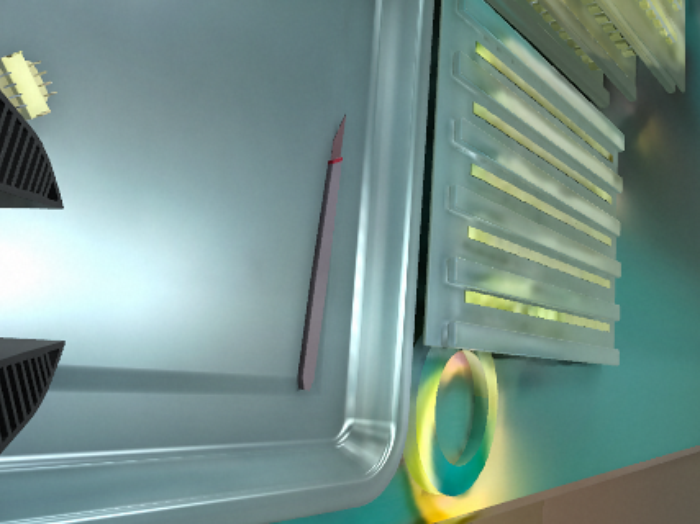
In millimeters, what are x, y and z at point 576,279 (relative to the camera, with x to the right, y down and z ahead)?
(174, 13, 559)

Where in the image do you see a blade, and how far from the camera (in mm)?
(320, 264), 320 mm

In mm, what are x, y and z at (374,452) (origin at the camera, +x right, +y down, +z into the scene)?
(11, 88, 332)

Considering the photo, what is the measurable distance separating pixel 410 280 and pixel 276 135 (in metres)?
0.10

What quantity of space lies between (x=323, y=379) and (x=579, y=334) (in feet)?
0.99

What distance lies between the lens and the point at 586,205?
0.56 m

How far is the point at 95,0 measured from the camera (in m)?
0.23

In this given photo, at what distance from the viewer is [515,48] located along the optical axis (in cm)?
45.7

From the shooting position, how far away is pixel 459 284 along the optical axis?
39.1cm

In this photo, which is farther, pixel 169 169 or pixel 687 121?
pixel 687 121

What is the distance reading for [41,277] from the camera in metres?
0.22

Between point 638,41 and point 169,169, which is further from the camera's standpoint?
point 638,41

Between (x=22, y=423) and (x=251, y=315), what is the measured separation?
139mm

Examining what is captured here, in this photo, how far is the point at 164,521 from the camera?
0.751 ft

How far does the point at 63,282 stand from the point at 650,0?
1.613 ft

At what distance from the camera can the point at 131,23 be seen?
24.5 centimetres

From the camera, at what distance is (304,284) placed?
0.32 metres

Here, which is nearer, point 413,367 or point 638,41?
point 413,367
